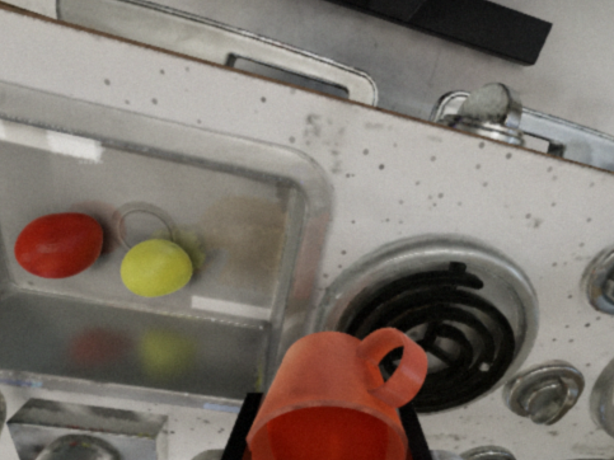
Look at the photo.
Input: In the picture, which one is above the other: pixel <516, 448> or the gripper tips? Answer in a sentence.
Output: In the picture, the gripper tips are above pixel <516, 448>.
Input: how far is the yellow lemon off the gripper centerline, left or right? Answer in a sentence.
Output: To line the gripper up with the yellow lemon, it needs to move 11.5 centimetres left.
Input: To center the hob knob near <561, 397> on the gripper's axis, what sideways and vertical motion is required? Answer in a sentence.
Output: To line the gripper up with the hob knob near <561, 397> in its own frame, it should move 14.8 centimetres right and 4.3 centimetres down.
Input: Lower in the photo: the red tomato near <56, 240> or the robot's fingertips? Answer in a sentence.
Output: In the photo, the robot's fingertips appear lower than the red tomato near <56, 240>.
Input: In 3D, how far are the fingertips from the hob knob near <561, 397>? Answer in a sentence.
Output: Measured from the fingertips, the hob knob near <561, 397> is 16.2 centimetres away.
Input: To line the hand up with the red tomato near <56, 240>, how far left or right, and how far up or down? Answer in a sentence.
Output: Depth aside, aligning with the red tomato near <56, 240> needs a move of 17.5 centimetres left and 5.4 centimetres up.
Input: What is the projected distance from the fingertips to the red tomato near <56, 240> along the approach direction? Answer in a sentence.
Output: The gripper's remaining advance to be level with the red tomato near <56, 240> is 7.6 centimetres.
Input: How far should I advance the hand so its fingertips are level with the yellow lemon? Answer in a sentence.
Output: The along-axis distance from the fingertips to the yellow lemon works out to 7.9 centimetres.
